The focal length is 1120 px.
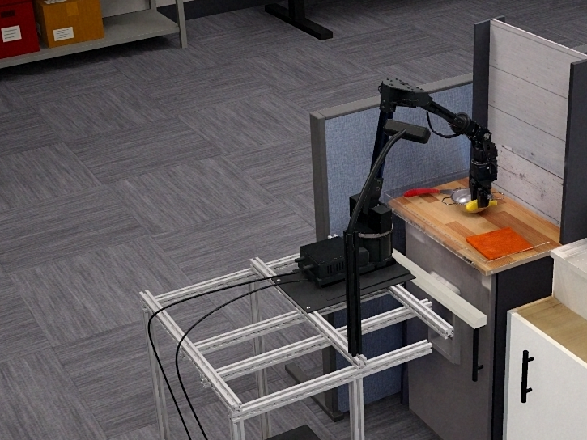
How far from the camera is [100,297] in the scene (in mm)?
3512

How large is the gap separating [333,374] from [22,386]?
1338mm

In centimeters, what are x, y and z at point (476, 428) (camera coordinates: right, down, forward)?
(42.2, 48.1, 258.3)

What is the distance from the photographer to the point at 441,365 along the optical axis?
8.710 ft

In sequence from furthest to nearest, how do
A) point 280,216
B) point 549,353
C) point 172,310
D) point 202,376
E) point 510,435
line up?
point 280,216 > point 172,310 > point 510,435 > point 549,353 > point 202,376

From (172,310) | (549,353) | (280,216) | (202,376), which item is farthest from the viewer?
(280,216)

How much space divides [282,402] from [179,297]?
442mm

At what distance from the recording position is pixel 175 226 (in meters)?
3.922

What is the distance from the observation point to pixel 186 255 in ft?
12.229

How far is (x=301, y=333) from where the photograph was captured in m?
3.262

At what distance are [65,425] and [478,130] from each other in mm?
1344

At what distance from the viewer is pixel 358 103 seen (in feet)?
8.463

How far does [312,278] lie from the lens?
230.7 centimetres

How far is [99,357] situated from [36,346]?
0.687 ft

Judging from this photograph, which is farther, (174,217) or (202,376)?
(174,217)

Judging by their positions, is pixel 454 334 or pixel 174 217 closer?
pixel 454 334

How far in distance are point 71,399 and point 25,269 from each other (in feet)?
2.595

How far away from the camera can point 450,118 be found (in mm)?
2356

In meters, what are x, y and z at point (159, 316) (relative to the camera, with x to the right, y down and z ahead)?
(-0.267, 0.194, 2.240)

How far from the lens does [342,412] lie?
9.559 ft

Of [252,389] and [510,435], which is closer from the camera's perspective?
[510,435]

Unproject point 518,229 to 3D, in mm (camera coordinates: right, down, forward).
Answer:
(501, 21, 2490)

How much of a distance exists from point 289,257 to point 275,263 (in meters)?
0.038
